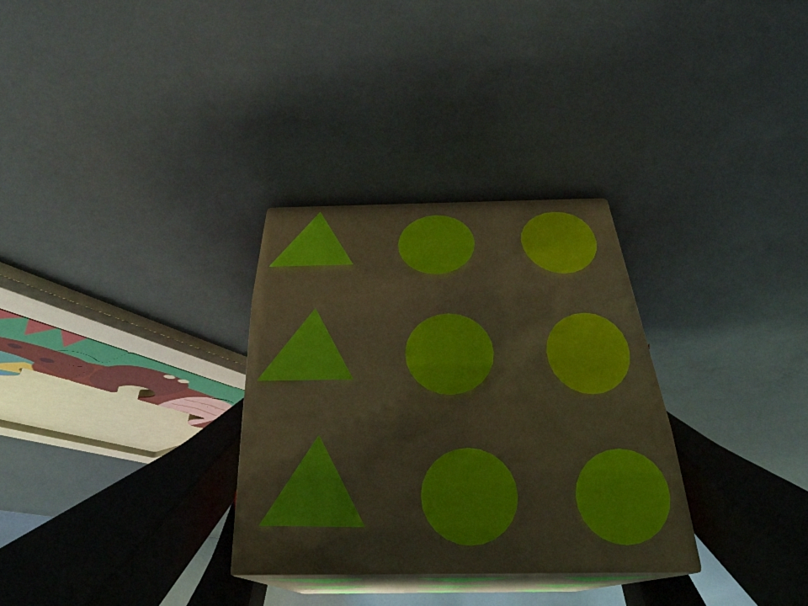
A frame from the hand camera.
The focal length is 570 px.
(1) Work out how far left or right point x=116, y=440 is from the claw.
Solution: Left by 4.6 in
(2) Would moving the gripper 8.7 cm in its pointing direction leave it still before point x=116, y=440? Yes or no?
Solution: No
